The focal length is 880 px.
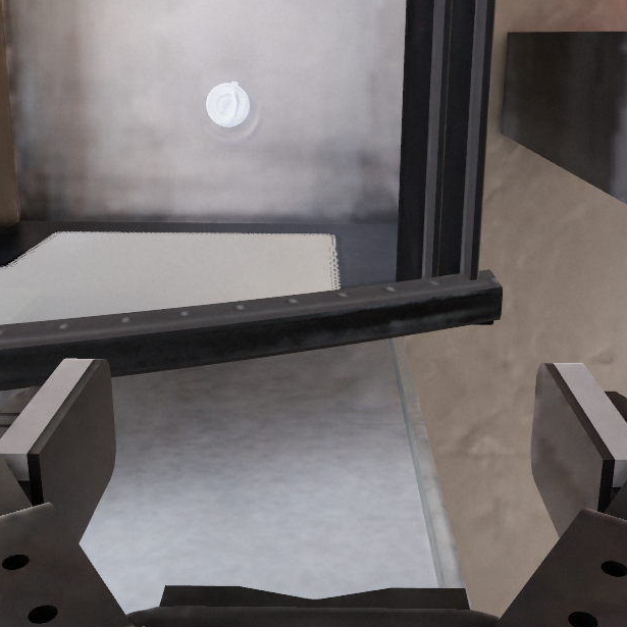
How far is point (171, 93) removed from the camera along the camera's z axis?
61.0cm

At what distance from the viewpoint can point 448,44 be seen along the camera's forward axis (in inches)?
16.91

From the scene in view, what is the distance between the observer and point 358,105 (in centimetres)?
61.1

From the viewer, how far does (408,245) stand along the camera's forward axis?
47.4cm

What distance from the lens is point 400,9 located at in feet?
1.940

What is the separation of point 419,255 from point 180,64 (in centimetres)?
24.0

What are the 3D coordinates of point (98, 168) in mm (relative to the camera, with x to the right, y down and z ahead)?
(-153, -103, 626)

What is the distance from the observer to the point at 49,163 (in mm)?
626

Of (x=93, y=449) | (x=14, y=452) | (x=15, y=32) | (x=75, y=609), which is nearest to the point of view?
(x=75, y=609)

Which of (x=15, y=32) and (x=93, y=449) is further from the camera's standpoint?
(x=15, y=32)

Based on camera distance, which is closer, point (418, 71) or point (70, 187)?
point (418, 71)

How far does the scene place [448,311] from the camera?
1.415 ft

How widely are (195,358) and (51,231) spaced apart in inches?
10.57

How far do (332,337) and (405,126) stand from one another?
0.123m

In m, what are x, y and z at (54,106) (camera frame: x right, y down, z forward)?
(-0.181, -0.144, 0.614)

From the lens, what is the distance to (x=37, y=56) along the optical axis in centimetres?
60.3

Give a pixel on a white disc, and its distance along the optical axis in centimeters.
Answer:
(225, 104), 60.7 centimeters

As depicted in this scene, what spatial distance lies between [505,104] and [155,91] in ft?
2.437
